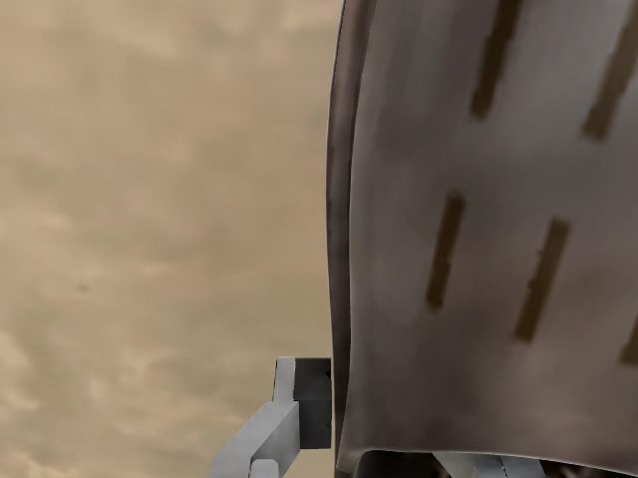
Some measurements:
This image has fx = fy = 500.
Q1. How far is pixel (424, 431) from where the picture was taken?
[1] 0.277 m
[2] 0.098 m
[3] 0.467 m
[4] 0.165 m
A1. [2] 0.098 m

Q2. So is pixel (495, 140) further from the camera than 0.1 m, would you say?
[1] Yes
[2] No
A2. [2] No

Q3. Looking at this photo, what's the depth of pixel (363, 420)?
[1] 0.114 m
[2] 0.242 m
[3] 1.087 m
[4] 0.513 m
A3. [1] 0.114 m

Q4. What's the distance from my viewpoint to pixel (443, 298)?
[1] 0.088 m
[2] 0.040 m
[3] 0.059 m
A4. [1] 0.088 m

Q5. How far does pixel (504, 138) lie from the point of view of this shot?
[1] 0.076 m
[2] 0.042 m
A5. [1] 0.076 m

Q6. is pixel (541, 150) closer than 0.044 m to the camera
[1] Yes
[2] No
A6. [2] No

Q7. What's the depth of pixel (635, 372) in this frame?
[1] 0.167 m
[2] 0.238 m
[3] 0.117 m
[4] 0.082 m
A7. [4] 0.082 m

